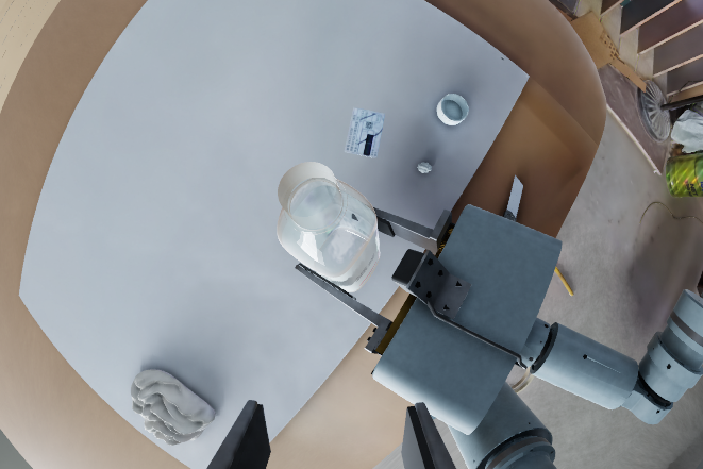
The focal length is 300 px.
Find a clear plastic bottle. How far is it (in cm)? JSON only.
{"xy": [335, 222], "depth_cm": 17.2}
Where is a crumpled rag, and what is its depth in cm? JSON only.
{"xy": [167, 409], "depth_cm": 34.1}
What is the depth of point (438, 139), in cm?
36.3
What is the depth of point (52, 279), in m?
0.371
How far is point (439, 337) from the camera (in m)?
0.184
